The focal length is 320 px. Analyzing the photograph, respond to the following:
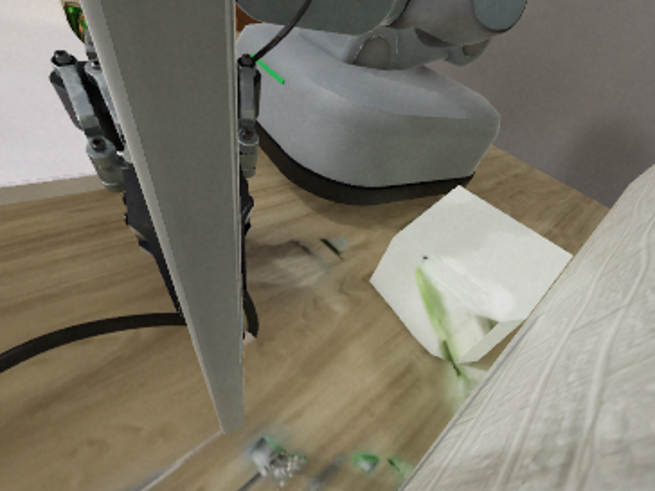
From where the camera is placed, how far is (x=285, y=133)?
65.5cm

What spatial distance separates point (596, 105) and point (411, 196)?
1048 mm

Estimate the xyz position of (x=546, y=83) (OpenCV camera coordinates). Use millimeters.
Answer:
(886, -661, 1339)

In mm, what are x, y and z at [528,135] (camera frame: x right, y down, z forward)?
(872, -481, 1434)

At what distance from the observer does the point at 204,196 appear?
0.070m

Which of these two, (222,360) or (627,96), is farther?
(627,96)

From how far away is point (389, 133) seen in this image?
58.5 centimetres

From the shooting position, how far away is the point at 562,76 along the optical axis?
1298mm

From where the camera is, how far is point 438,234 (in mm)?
555

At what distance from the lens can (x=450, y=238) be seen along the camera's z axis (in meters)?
0.554

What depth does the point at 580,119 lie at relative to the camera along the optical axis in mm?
1299

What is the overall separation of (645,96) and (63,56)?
1.657 metres

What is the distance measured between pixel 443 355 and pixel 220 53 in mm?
541

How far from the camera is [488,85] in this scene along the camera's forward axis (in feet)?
4.860

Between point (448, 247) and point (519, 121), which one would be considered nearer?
point (448, 247)

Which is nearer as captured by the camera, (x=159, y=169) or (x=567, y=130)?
(x=159, y=169)

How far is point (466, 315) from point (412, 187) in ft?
1.193
